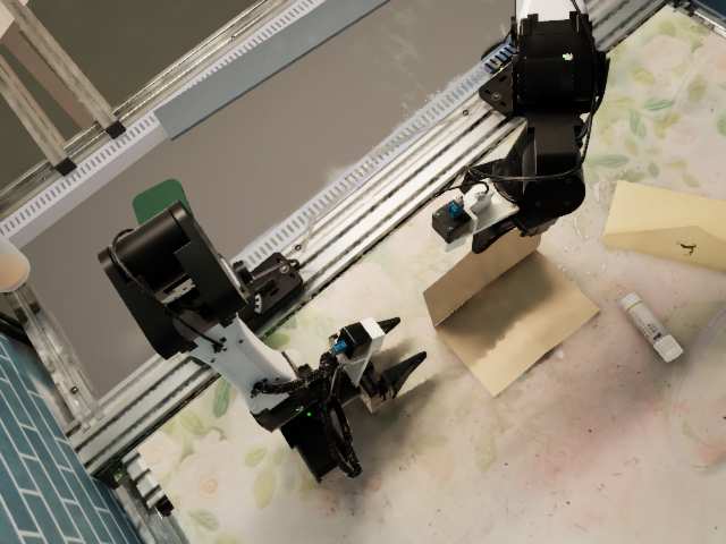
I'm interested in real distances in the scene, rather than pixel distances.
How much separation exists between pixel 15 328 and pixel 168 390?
0.306 metres

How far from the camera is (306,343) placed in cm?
99.0

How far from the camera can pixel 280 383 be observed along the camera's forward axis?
741 millimetres

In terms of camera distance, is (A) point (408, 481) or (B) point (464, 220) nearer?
(B) point (464, 220)

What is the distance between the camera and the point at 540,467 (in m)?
0.856

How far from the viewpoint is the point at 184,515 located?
91.9 cm

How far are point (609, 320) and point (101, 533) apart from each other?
72.2 cm

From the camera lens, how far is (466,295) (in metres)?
0.937

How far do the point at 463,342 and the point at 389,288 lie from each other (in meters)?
0.140

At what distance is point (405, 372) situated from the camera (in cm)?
90.5

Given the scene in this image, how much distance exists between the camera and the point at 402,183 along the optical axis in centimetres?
108.4

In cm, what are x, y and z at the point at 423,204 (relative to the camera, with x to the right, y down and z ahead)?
(9.7, -10.8, 107.8)

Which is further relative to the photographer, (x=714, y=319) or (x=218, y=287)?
(x=714, y=319)

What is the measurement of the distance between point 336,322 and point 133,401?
0.326 m

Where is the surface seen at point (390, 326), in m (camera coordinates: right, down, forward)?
(0.038, 0.076, 0.930)

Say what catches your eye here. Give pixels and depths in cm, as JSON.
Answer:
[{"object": "tan envelope", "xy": [647, 226], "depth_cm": 96.2}, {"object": "white glue stick", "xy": [650, 330], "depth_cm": 87.8}, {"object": "brown folded paper", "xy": [525, 325], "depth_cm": 92.6}]

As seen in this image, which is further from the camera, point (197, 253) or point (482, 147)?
point (482, 147)

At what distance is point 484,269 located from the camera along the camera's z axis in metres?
0.915
